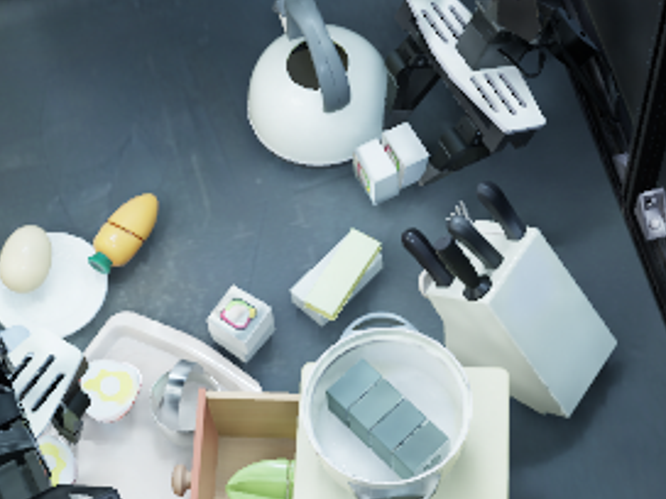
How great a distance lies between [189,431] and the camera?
1.266 meters

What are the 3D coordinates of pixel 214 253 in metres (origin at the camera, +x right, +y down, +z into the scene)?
(-0.100, 0.003, 1.376)

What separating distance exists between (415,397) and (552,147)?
0.318 m

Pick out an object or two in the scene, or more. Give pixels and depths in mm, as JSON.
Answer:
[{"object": "cooking pot", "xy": [439, 395], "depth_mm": 1180}, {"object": "white round kettle", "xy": [324, 94], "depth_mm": 1330}]

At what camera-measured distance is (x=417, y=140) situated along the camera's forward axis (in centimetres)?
137.0

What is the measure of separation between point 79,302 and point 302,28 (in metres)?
0.289

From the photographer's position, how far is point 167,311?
1353 millimetres

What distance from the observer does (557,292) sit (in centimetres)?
123.6

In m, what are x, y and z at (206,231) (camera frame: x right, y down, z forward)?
(-0.107, -0.015, 1.386)

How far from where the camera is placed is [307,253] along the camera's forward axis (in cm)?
137.1

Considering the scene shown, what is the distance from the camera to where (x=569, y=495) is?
4.138ft

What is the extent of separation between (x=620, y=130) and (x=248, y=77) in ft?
1.063

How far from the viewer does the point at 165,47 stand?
1.475 meters

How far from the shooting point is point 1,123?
1.449 metres
